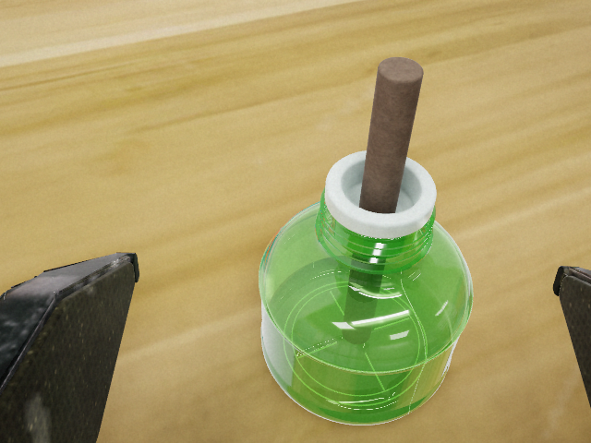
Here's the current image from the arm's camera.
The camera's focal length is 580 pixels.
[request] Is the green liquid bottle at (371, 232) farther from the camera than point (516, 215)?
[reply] nope
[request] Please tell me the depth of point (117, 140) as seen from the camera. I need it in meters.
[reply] Maybe 0.194 m.
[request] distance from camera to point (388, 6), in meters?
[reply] About 0.265 m.
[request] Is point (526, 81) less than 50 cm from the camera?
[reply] yep
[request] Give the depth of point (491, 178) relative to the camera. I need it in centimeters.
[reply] Depth: 18.5 cm.
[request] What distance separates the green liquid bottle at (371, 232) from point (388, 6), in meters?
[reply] That's roughly 0.195 m.
